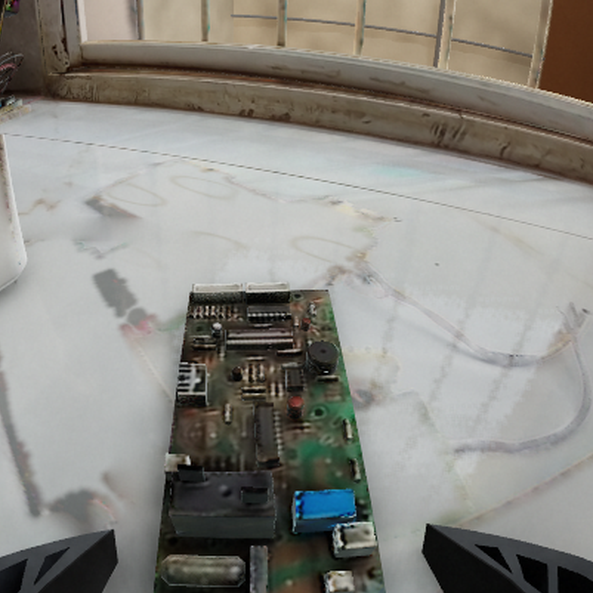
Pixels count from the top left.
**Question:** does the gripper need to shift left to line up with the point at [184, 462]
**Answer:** yes

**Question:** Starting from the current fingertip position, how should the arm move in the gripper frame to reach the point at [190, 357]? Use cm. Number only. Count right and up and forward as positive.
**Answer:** [-2.9, 4.4, 7.8]

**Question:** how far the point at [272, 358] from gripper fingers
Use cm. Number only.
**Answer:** 8.9

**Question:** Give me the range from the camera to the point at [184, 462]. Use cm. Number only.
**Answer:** 13.7

